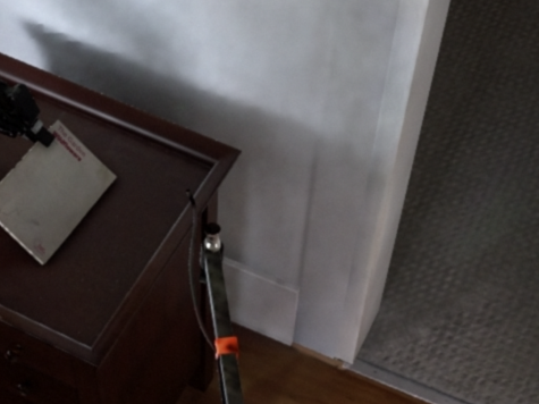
Question: Before I pick it up, is the book located at [41, 215] wider than 0.25 metres? True or false?
Answer: False.

